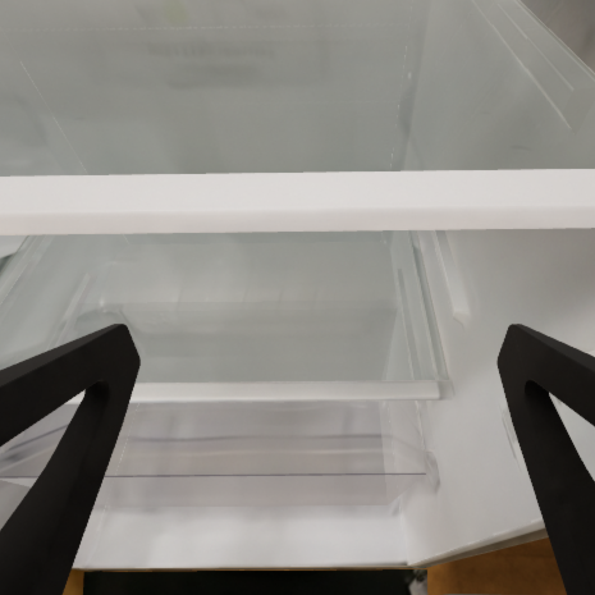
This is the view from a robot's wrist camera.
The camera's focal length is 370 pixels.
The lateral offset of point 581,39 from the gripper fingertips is 103 mm right.
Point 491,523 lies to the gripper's right.
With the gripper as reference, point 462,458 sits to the right.
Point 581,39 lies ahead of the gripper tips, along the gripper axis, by 106 mm.
